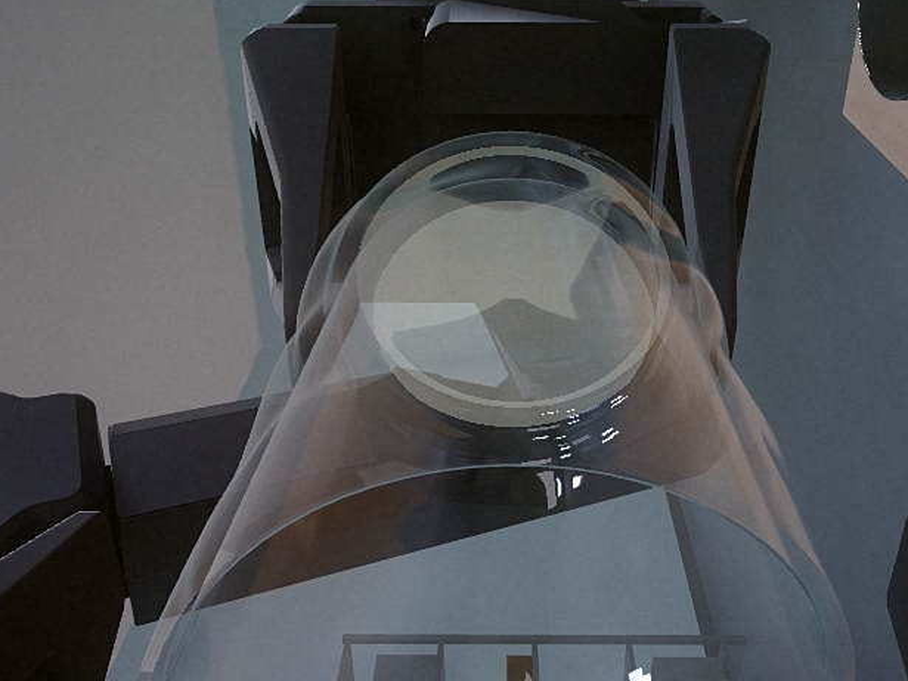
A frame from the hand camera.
[request] Is the point at (657, 151) higher or lower than the gripper's aim point in the wrist camera, and by what distance?
[reply] 0.7 cm up
[request] how far is the point at (657, 151) off the gripper centerline, left or right?
[reply] 3.5 cm to the right
[request] Tell me the along-axis distance from the gripper's tips to the point at (657, 151).
[reply] 11.4 cm
